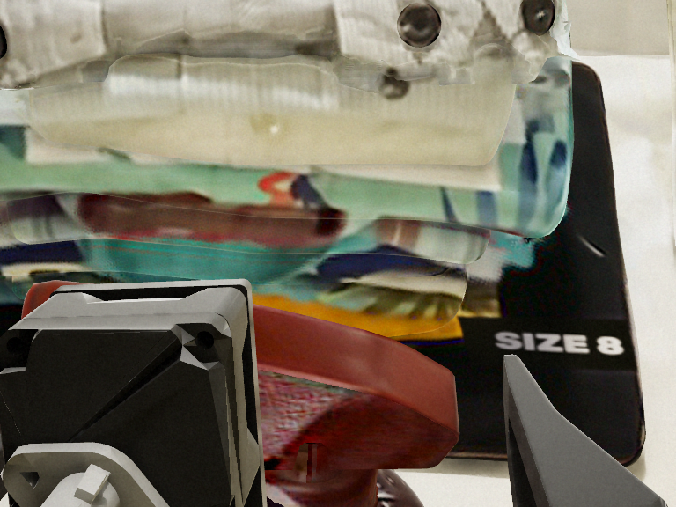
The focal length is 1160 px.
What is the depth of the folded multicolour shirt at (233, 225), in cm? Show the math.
Physical size ≈ 17.3 cm
Opposite edges: (8, 216), (489, 237)
Apparent size = √((489 − 8)² + (237 − 216)²) = 481 px
Distance from the camera = focal length × physical size ÷ apparent size = 1160 × 17.3 ÷ 481 = 41.7 cm
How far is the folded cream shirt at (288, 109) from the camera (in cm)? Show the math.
Physical size ≈ 16.0 cm
Opposite edges: (32, 117), (512, 103)
Apparent size = √((512 − 32)² + (117 − 103)²) = 480 px
Distance from the camera = focal length × physical size ÷ apparent size = 1160 × 16.0 ÷ 480 = 38.7 cm
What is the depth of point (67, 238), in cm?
42.5
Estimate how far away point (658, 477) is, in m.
0.457
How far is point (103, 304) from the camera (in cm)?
13.6
